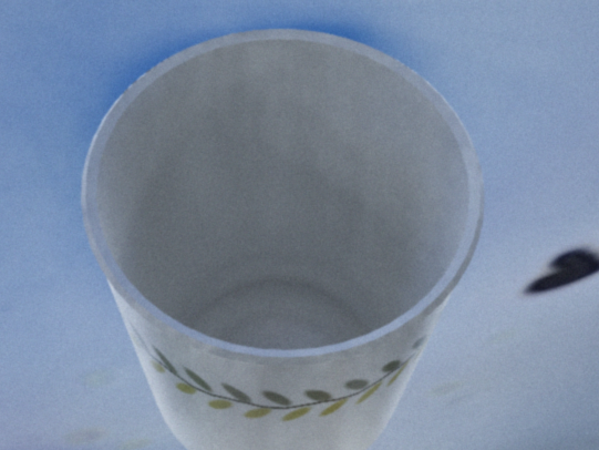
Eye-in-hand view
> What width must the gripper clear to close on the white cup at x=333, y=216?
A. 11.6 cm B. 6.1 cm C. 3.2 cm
B. 6.1 cm
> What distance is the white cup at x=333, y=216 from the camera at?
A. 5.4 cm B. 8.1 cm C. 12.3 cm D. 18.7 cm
D. 18.7 cm
